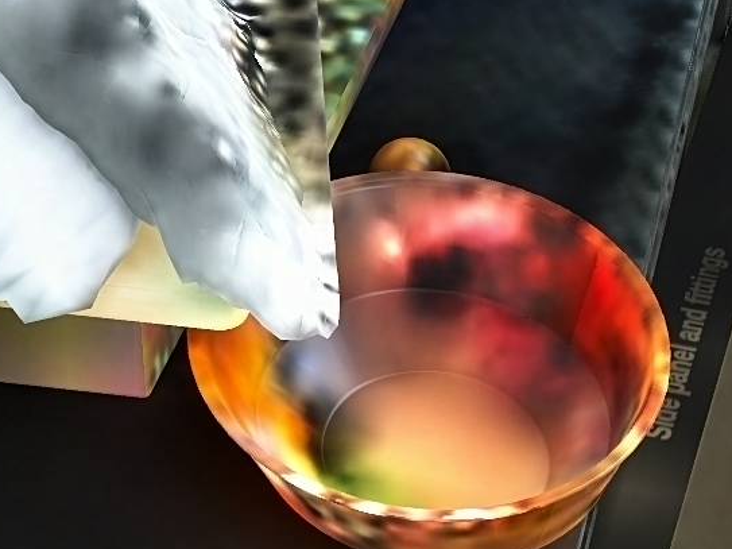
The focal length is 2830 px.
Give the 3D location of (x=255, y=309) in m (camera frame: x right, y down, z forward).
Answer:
(-0.037, 0.012, 0.935)

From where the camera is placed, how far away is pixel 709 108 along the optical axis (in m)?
1.44

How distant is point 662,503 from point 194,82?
36.6 cm

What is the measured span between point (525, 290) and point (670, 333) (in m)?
0.26

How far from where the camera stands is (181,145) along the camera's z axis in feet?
3.10

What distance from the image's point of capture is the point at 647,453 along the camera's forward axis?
4.107 feet

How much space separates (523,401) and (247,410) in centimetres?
10.7

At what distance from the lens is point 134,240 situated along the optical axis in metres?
0.97

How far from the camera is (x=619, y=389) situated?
102.4cm

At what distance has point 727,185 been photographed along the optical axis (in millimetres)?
1392

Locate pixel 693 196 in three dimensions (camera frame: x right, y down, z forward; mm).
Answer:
(161, -38, 1386)

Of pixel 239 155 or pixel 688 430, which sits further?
pixel 688 430

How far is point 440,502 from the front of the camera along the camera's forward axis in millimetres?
1015

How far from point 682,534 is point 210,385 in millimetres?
313

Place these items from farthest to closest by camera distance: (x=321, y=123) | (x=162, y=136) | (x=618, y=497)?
(x=618, y=497) > (x=321, y=123) > (x=162, y=136)

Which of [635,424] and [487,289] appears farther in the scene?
[487,289]

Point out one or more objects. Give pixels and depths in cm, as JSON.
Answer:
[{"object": "orange bowl", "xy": [508, 440], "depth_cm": 103.9}]

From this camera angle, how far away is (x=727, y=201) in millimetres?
1383
